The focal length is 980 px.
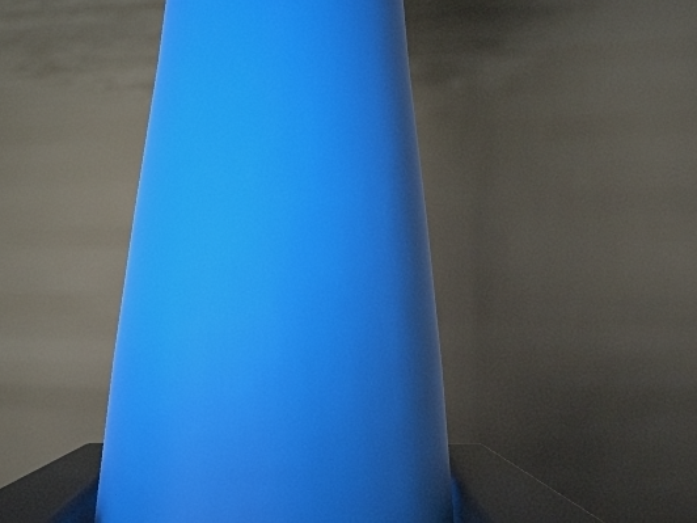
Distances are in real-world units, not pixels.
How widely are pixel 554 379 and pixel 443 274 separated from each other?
2.3cm

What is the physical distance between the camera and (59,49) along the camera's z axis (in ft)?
0.627

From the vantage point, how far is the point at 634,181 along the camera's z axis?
0.468ft

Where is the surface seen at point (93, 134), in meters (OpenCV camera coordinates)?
(-0.047, -0.023, 0.179)

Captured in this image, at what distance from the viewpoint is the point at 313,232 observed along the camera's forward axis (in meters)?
0.080

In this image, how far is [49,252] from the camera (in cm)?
17.1

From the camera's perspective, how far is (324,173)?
0.083 metres

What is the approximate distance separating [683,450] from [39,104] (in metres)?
0.131

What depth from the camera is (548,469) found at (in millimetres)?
129

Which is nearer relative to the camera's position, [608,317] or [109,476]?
[109,476]

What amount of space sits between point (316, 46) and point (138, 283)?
0.089 feet

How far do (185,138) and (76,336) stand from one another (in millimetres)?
84

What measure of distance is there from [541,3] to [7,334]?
0.105m

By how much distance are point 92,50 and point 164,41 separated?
97 mm

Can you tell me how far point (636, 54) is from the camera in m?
0.151

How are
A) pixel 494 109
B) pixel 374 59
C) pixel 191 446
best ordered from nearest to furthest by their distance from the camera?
pixel 191 446 < pixel 374 59 < pixel 494 109

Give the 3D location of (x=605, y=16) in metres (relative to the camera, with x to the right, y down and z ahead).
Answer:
(0.041, -0.039, 0.156)

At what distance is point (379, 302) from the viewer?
80mm

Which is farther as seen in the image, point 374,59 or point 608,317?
point 608,317

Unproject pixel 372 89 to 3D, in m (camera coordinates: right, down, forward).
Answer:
(0.002, -0.016, 0.091)

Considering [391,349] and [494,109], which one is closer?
[391,349]

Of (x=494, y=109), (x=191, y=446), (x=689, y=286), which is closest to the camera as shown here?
(x=191, y=446)

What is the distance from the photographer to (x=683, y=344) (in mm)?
131
